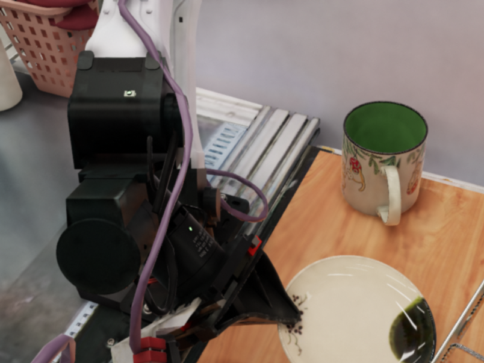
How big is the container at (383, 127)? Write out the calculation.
Physical size ≈ 14.7 cm
Edges: (373, 216), (389, 101)
Apparent size = √((389 - 373)² + (216 - 101)²) = 116 px
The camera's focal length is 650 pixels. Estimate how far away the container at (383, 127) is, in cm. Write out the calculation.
Distance from the camera = focal length × physical size / apparent size = 650 × 14.7 / 116 = 82.4 cm
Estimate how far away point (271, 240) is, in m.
0.81
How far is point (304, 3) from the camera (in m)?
0.86
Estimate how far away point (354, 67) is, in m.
0.90
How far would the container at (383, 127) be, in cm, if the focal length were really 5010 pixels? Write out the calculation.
Distance from the camera = focal length × physical size / apparent size = 5010 × 14.7 / 116 = 634.9 cm
